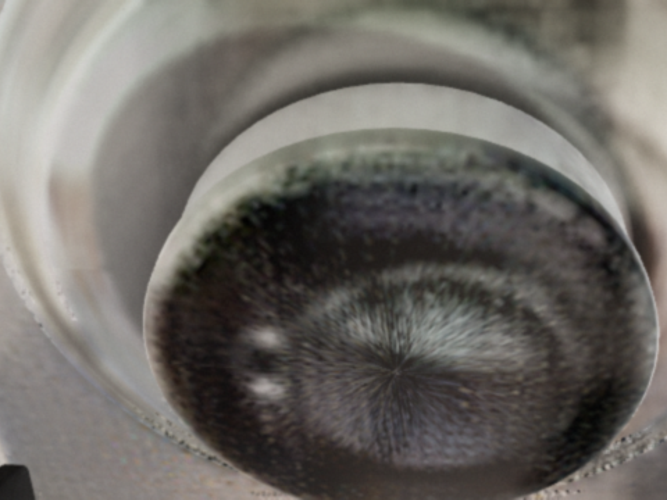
the burner cap at pixel <395, 372> depth (from camera) (centimetres):
12.7
lens-to-spot at pixel <406, 436> distance (centimetres):
13.5
depth at the spot at pixel <38, 170> (centimetres):
13.9
the spot at pixel <552, 235> depth (from camera) (centimetres):
11.0
nearer item, the spot at pixel <370, 247> vs the spot at pixel <649, 268>:
spot at pixel <370, 247>
depth at the spot at pixel <613, 403> (centimetres):
12.8
3D distance between the burner cap at pixel <395, 372> and the spot at pixel <552, 235> (centimetres):
3.2
